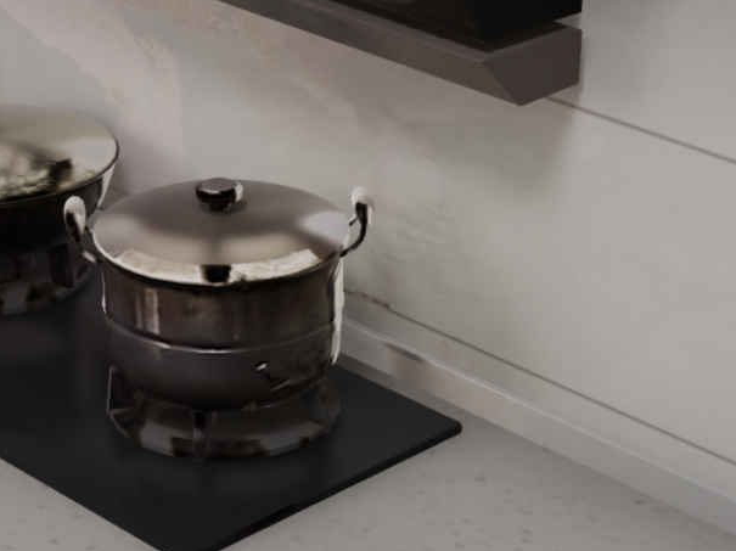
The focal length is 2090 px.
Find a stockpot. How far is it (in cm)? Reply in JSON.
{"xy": [231, 251], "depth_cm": 205.0}
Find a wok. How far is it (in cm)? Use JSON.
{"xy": [3, 158], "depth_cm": 235.8}
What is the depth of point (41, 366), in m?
2.294
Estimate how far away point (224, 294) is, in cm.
203.3
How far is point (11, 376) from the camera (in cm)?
227.2
